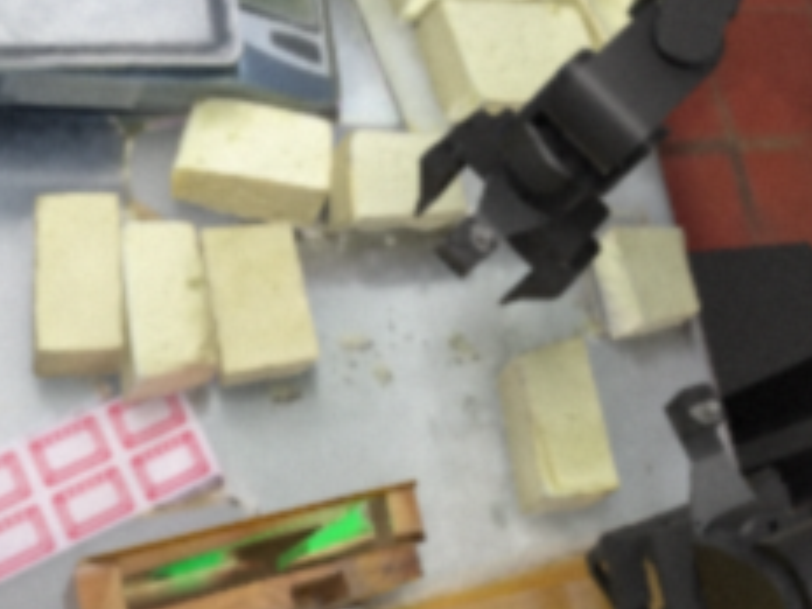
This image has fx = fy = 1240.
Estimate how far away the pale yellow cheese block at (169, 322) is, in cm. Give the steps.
Real span ≈ 12.2 cm
Opposite edges: (169, 220), (169, 394)
Span in the image = 394 - 220 = 174 px
Depth = focal length · real span / span in the image = 1240 · 12.2 / 174 = 86.9 cm
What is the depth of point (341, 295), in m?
0.967
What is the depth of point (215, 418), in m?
0.896
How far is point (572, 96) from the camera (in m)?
0.740
